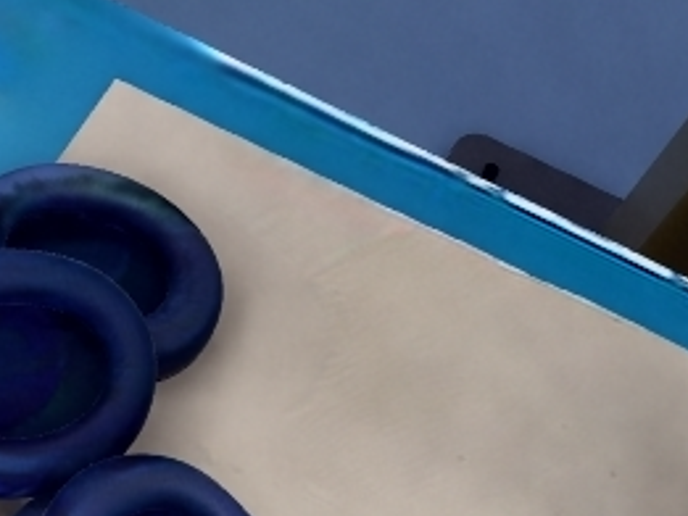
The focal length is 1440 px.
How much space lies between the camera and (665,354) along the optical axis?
57.0 centimetres

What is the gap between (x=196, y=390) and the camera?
0.518 m

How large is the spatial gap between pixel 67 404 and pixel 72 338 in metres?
0.022

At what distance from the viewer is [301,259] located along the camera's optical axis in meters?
0.553

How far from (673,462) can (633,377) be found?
0.114 ft

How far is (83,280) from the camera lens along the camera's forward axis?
1.549ft

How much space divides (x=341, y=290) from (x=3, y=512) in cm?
15.2

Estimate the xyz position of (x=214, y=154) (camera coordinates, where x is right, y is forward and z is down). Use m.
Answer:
(-0.051, 0.567, -0.041)

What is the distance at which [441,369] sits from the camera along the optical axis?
545 millimetres

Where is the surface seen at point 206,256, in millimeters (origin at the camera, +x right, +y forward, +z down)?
(-50, 521, 0)

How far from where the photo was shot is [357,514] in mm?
510

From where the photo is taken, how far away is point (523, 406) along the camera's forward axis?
1.788 ft

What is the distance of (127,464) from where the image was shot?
455 mm

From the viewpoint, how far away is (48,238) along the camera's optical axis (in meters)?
0.529

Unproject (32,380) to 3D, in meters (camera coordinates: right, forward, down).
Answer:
(-0.104, 0.477, 0.041)
